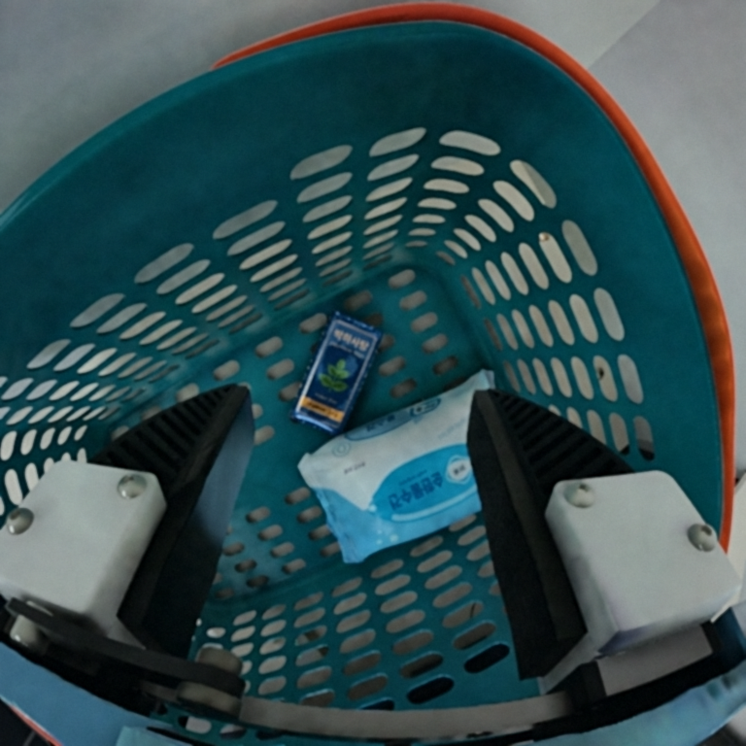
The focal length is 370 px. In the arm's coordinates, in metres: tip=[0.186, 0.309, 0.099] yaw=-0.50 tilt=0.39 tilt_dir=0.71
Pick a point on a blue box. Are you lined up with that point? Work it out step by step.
Blue box: pixel (328, 395)
Spot straight below the gripper: (345, 382)
Gap right in the image ≈ -0.011 m
Gap up in the image ≈ -0.009 m
Image right, in the arm's axes = (cos(yaw), sin(yaw)) = (cos(-0.50), sin(-0.50)) = (0.878, -0.479)
Image up, in the arm's axes = (-sin(yaw), cos(yaw)) = (0.479, 0.878)
Move = gap right × image right + gap up × image up = -0.011 × (0.878, -0.479) + (-0.009) × (0.479, 0.878) = (-0.014, -0.003) m
Goal = tip + move = (0.186, 0.309) + (-0.014, -0.003) = (0.172, 0.306) m
Distance to move = √((-0.014)² + (-0.003)²) = 0.014 m
Lined up (within 0.02 m)? 0.014 < 0.02, so yes
